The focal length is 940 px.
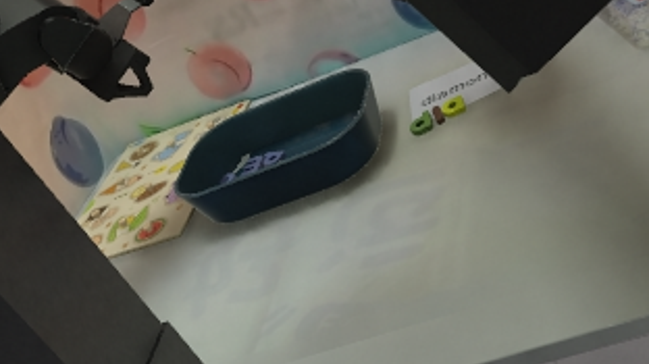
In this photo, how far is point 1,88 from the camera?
0.93m

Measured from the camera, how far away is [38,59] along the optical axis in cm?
95.4

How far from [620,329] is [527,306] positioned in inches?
3.15

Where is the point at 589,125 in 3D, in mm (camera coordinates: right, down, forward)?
(246, -52, 855)

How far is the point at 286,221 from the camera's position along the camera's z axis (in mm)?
1006

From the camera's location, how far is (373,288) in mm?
831

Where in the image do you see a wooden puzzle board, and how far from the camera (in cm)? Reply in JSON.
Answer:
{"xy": [157, 169], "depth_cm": 129.0}

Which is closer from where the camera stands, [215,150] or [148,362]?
[148,362]

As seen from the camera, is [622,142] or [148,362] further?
[622,142]

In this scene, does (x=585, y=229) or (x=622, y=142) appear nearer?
(x=585, y=229)

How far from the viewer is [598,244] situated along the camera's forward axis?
72.3 cm

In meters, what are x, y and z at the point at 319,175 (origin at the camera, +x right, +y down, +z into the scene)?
(-0.005, -0.007, 0.991)

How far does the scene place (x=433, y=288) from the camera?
787 millimetres

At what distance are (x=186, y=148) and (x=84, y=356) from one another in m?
0.83

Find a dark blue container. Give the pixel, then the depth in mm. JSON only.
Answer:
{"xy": [344, 119], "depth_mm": 1109}

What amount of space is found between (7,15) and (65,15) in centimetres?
5.4

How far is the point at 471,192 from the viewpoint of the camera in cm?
87.0

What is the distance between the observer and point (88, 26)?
38.00 inches

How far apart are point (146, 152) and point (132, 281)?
0.32 meters
